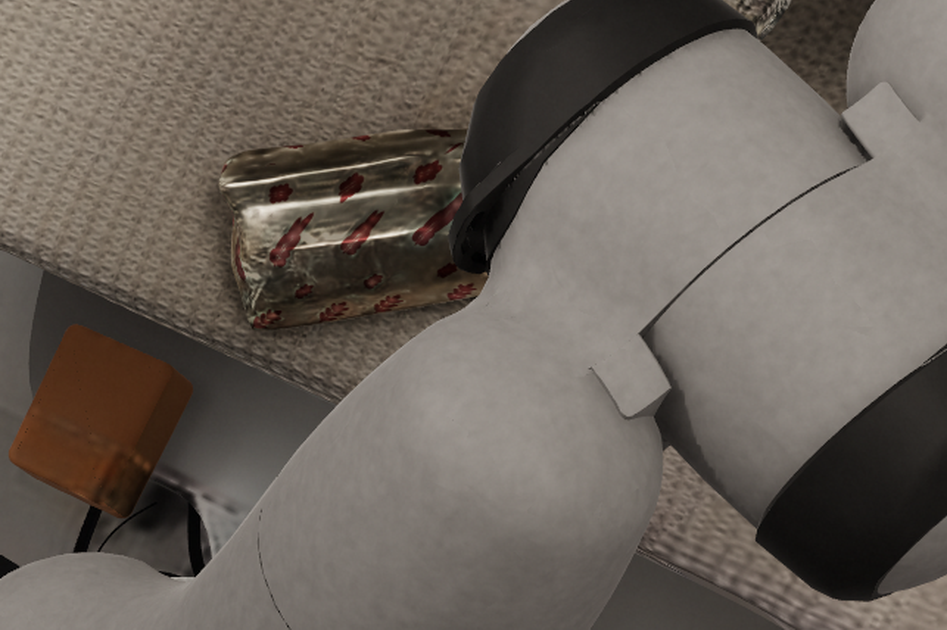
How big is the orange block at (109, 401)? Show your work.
True size ≈ 11.0 cm
Edge pixels: (66, 492), (135, 349)
Size in the image = sqrt((135 - 66)^2 + (492 - 349)^2) = 159 px
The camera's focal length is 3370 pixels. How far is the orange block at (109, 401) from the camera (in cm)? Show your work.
Distance = focal length * true size / size in the image = 3370 * 11.0 / 159 = 233.1 cm
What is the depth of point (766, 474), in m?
1.02
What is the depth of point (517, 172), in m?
1.05
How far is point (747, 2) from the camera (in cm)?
155.2
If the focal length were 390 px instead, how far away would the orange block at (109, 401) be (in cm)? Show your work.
Distance = focal length * true size / size in the image = 390 * 11.0 / 159 = 27.0 cm
